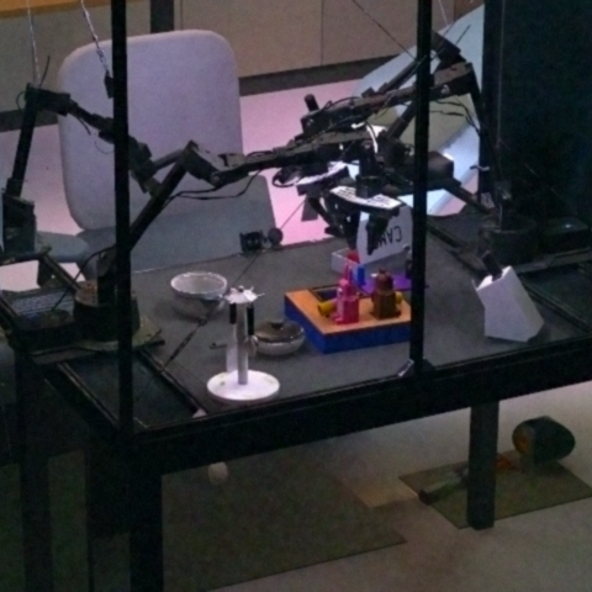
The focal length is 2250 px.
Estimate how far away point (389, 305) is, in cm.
450.7
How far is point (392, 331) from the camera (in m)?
4.507
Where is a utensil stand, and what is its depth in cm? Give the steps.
Location: (259, 384)
Edge pixels: (243, 287), (243, 404)
Apparent size = 404 - 287 = 117 px
Actual size ≈ 22.0 cm
Depth = focal length × actual size / apparent size = 2250 × 22.0 / 117 = 423.1 cm
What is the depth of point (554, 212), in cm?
501.8
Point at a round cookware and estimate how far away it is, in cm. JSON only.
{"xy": [269, 333], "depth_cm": 446.1}
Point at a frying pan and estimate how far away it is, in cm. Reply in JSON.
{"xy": [274, 349], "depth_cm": 444.3}
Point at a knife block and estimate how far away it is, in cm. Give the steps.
Location: (509, 299)
Edge pixels: (484, 277), (523, 342)
Apparent size = √((523 - 484)² + (342 - 277)²) = 76 px
Actual size ≈ 15.4 cm
Depth = focal length × actual size / apparent size = 2250 × 15.4 / 76 = 455.9 cm
